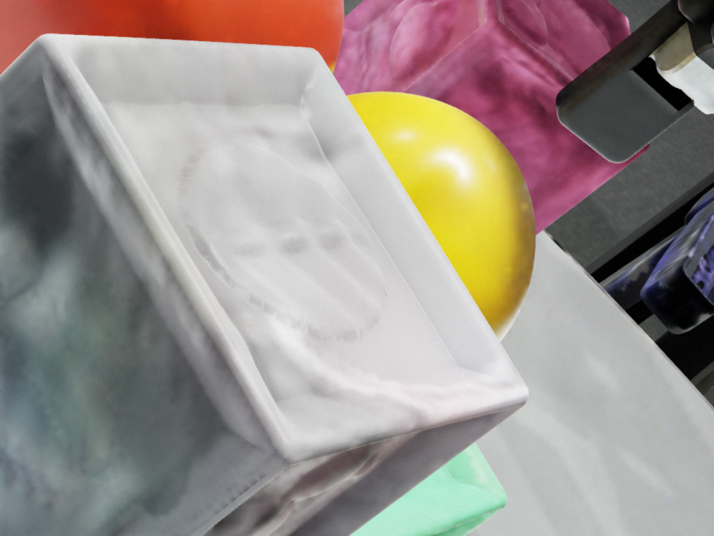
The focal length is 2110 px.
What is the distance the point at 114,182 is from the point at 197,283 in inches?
0.56

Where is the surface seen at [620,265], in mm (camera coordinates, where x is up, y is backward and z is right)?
(2, -1787, 223)

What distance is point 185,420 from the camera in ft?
0.727

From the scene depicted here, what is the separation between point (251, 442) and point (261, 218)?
0.034 metres

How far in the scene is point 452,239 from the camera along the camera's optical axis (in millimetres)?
409

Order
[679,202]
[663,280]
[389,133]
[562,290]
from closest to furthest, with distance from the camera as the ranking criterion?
[389,133] → [562,290] → [663,280] → [679,202]

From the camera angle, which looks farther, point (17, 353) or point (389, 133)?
point (389, 133)

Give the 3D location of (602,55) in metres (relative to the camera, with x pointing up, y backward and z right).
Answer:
(0.051, -0.509, 0.059)

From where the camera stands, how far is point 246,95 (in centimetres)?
25.4

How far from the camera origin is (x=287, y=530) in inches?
10.41

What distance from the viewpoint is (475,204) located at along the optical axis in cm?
41.2

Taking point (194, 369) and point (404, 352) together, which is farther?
point (404, 352)

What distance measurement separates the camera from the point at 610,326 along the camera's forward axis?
0.553m

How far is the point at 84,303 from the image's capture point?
0.227 m

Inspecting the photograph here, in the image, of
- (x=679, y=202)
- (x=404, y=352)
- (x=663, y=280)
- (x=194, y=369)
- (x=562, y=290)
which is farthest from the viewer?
(x=679, y=202)

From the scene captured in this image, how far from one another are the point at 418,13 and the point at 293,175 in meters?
0.259

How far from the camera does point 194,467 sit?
220 millimetres

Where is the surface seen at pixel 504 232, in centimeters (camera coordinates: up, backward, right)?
(0.7, -41.5, 2.9)

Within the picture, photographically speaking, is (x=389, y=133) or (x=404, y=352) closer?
(x=404, y=352)

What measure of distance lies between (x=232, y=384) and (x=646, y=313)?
5.253 ft

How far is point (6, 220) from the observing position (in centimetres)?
23.3

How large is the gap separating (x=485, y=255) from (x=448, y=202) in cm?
1.3
